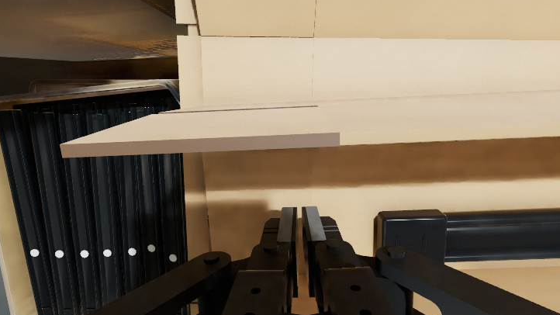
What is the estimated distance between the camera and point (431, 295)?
0.289ft

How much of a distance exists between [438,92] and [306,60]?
2.74 inches

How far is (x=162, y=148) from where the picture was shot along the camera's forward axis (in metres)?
0.069

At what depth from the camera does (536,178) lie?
0.180m

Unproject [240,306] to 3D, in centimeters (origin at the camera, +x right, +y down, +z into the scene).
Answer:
(-0.9, 3.3, 7.6)

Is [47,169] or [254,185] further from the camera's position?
[47,169]

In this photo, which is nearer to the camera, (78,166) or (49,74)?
(78,166)

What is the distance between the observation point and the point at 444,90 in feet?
0.572

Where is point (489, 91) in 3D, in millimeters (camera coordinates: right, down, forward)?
(107, -34, 174)

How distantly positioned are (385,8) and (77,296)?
52.1 cm

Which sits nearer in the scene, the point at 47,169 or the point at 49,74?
the point at 47,169

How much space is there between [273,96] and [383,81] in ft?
0.187

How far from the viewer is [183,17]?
174mm

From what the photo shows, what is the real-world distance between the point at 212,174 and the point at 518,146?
0.527 ft

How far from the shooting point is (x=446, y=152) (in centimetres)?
17.8

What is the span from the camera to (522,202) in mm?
183

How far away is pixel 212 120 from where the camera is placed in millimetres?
93
